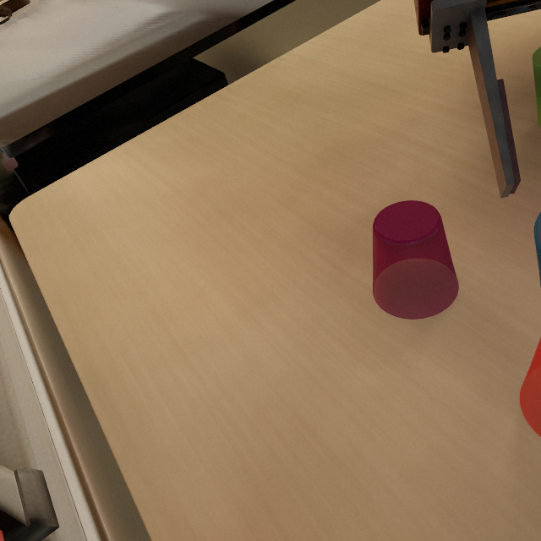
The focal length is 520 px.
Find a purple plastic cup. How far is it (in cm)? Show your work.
Pixel: (400, 275)
Edges: (415, 200), (415, 319)
Size in the image = 319 - 200 = 119 px
Real size ≈ 10.3 cm
Depth = focal length * real size / size in the image = 520 * 10.3 / 119 = 45.0 cm
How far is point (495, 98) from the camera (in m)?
0.255
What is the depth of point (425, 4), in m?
0.280
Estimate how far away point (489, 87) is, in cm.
25.7
